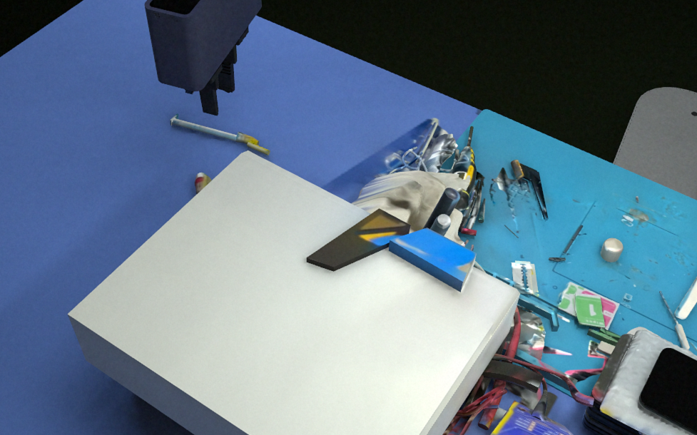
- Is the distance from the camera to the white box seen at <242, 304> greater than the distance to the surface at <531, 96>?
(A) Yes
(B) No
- B
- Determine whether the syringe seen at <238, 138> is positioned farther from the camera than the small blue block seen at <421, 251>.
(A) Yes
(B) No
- A
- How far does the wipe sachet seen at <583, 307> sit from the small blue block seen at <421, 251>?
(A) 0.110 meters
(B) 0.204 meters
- B
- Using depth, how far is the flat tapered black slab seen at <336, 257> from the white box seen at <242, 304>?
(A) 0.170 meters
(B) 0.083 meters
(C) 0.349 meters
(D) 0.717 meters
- B
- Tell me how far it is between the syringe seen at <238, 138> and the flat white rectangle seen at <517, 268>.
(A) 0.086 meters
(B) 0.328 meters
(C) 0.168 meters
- B
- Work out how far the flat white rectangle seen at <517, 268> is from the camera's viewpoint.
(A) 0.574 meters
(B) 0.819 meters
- B
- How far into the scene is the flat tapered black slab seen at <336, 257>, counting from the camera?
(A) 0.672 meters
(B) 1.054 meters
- A
